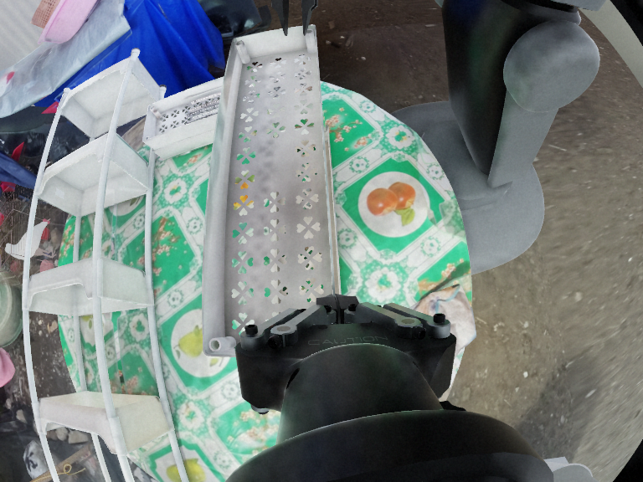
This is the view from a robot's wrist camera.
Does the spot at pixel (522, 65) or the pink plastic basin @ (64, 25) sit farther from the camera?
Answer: That's the pink plastic basin @ (64, 25).
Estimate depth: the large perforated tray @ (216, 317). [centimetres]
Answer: About 22.3 centimetres from the camera.
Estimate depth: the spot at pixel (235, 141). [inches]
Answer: The depth is 11.1 inches.
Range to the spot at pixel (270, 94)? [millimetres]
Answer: Around 496 millimetres.
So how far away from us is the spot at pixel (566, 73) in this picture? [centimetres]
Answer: I'd say 21.9 centimetres.
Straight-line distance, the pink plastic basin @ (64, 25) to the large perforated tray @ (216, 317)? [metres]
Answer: Straight line: 1.140 metres.
